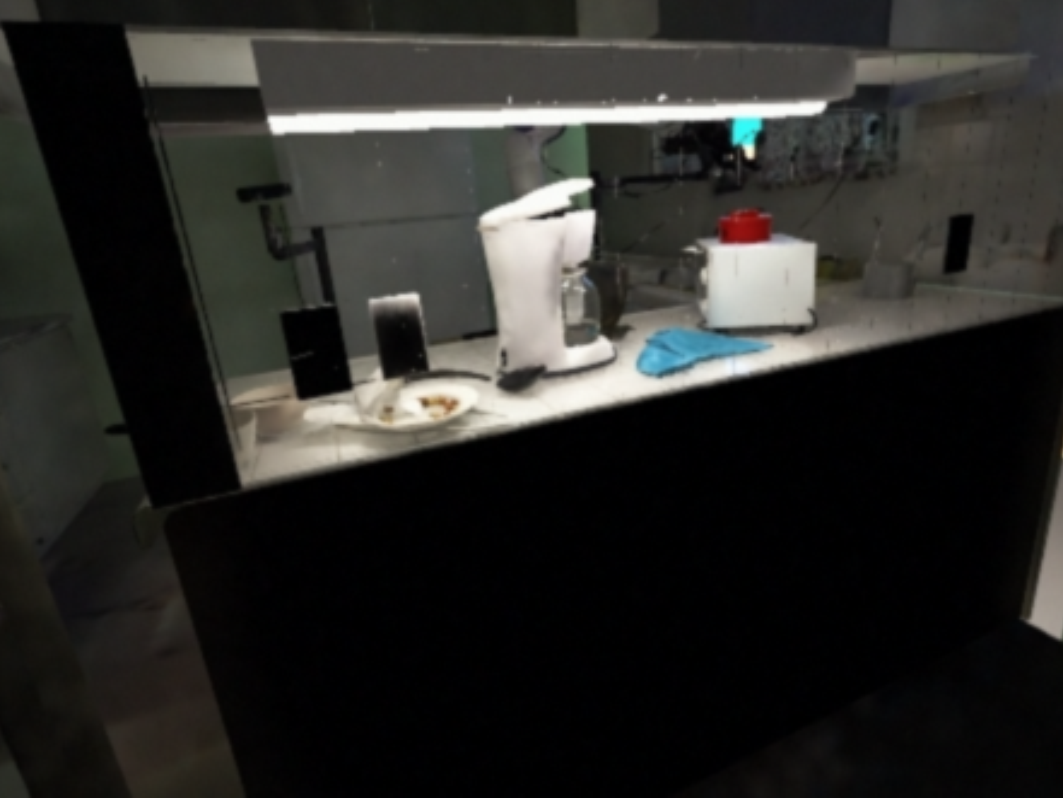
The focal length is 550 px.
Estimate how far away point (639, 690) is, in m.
1.08
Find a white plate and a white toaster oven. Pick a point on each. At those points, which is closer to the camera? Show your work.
White plate: pixel (398, 413), depth ≈ 90.4 cm
White toaster oven: pixel (758, 268), depth ≈ 121.6 cm
Comparison: 90.4 < 121.6
Closer to the camera: white plate
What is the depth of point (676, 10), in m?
1.09
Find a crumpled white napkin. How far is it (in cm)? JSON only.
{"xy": [377, 389], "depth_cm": 85.9}
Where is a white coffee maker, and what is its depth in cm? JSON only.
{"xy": [507, 244], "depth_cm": 96.3}
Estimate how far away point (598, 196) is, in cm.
202.1
